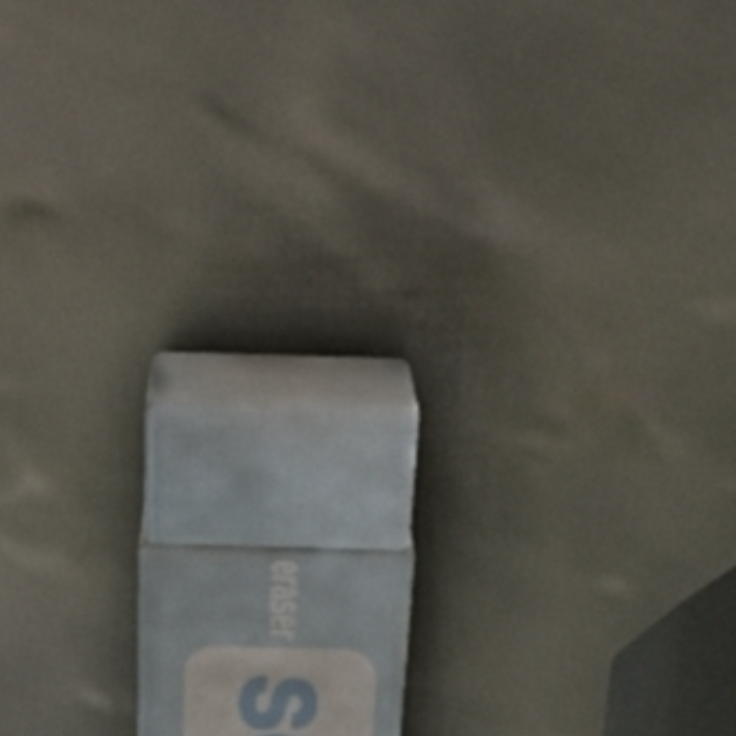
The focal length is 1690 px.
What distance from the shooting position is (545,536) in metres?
0.131

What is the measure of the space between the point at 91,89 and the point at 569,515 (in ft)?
0.158

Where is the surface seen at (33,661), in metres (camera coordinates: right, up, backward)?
(-0.027, -0.023, -0.133)

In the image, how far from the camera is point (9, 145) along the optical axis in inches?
4.56

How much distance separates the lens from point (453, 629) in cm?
13.4

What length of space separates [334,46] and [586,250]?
0.92 inches

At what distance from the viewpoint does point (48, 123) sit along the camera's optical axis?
11.5 centimetres

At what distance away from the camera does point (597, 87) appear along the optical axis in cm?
11.7

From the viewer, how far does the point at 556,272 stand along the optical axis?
0.122 meters

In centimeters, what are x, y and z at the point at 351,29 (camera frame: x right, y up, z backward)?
(-0.1, 2.3, -11.4)

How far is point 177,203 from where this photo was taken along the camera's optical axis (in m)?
0.118

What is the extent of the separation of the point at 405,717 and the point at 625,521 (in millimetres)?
24

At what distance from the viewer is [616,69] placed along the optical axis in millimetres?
116

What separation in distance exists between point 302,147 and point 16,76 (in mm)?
20

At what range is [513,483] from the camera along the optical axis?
0.129m

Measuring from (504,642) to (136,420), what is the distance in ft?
0.113

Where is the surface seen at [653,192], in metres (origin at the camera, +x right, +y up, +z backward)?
(0.020, 0.012, -0.120)
